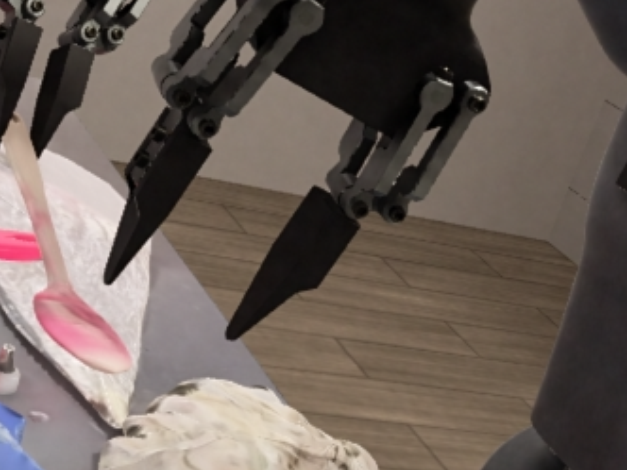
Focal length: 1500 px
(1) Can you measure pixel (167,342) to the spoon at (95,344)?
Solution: 67.3 centimetres
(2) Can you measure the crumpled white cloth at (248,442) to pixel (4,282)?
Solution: 27.5 centimetres
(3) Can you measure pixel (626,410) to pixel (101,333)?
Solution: 48.8 centimetres
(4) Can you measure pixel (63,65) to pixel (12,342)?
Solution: 47.8 centimetres
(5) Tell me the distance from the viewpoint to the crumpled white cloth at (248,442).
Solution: 99.9 centimetres
